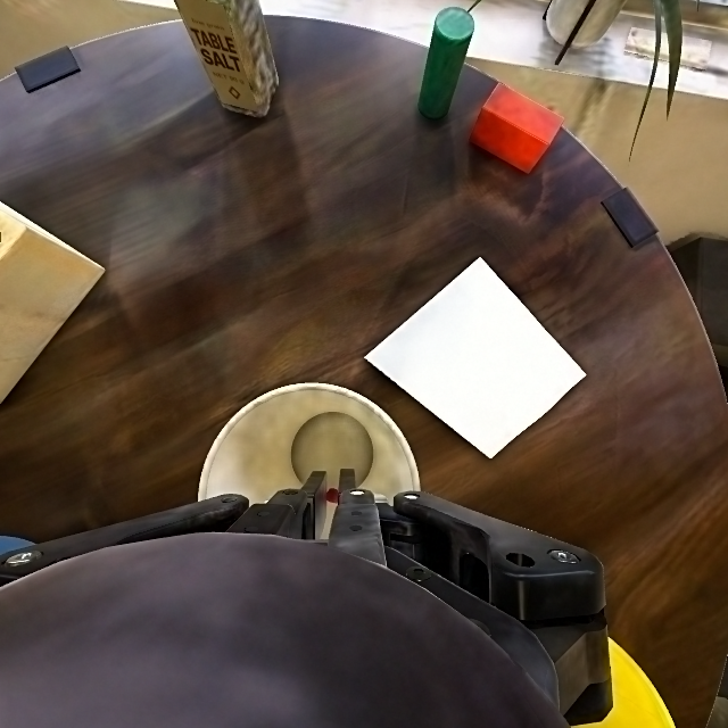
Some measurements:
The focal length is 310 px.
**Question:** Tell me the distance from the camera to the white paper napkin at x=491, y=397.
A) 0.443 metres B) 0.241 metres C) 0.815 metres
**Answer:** B

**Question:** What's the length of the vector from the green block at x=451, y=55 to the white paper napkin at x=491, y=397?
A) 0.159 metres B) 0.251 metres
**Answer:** B

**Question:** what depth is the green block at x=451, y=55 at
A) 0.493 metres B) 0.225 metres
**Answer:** B

